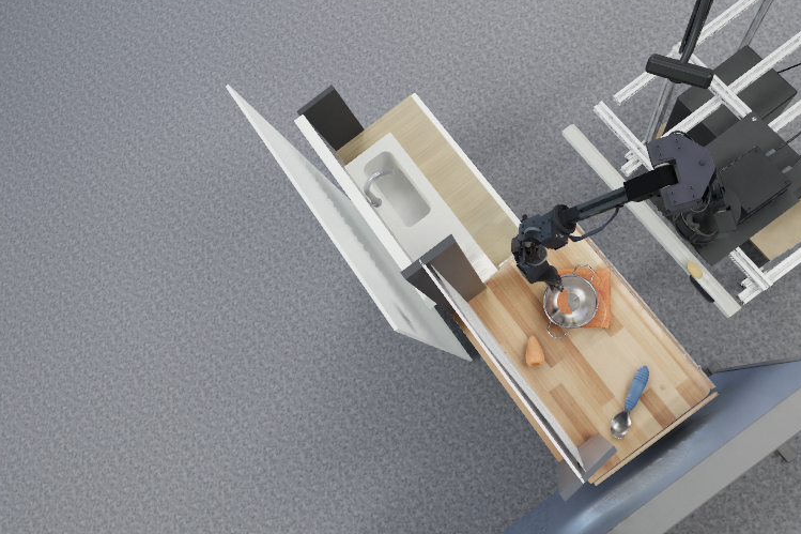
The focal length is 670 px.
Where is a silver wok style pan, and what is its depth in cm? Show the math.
Location: (582, 304)
Opposite edges: (543, 305), (597, 297)
Size in the image = √((597 - 543)² + (305 - 297)²) = 55 px
True size ≈ 9.7 cm
Distance from the camera = focal length × true size / size in the image = 670 × 9.7 / 55 = 118.2 cm
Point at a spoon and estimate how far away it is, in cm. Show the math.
Location: (620, 425)
Opposite edges: (614, 436), (648, 369)
Size in the image = √((648 - 614)² + (436 - 369)²) = 75 px
True size ≈ 13.1 cm
Distance from the camera = focal length × true size / size in the image = 670 × 13.1 / 75 = 117.0 cm
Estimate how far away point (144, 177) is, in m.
2.192
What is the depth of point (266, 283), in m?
2.017
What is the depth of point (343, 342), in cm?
192.6
